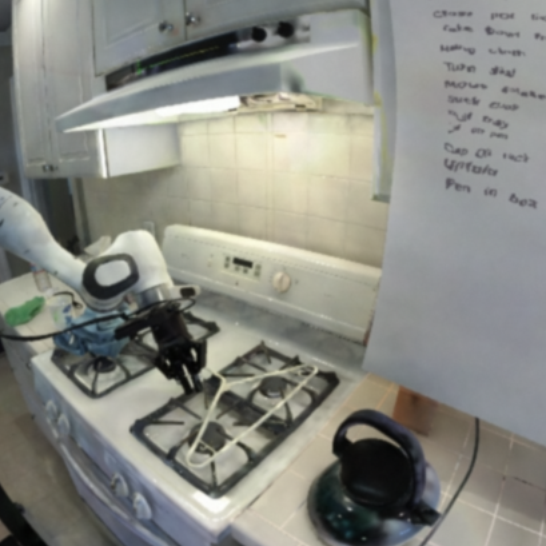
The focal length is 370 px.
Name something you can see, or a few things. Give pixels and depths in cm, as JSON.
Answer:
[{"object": "stove grate", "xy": [138, 425], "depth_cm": 66.1}, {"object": "kettle", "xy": [331, 505], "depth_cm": 46.9}]

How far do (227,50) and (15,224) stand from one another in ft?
1.679

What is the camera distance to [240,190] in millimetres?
1086

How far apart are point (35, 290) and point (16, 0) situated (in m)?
1.329

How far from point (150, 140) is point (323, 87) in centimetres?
79.5

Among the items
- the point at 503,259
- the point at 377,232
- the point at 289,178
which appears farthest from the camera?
the point at 289,178

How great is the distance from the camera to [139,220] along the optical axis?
1.434 meters

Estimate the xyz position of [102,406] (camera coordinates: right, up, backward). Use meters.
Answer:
(-0.385, -0.300, -0.726)

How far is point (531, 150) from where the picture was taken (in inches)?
14.50

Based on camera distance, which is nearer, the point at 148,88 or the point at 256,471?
the point at 148,88

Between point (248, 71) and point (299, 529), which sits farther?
point (299, 529)

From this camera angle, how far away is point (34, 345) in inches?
36.53

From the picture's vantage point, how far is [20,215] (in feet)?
1.886

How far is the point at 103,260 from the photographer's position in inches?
24.91

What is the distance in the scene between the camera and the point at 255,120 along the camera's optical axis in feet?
3.206

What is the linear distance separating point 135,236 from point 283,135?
0.496 m

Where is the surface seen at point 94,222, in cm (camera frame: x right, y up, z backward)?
(-88.0, 27.3, -166.7)

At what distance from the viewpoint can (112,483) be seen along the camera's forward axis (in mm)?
582
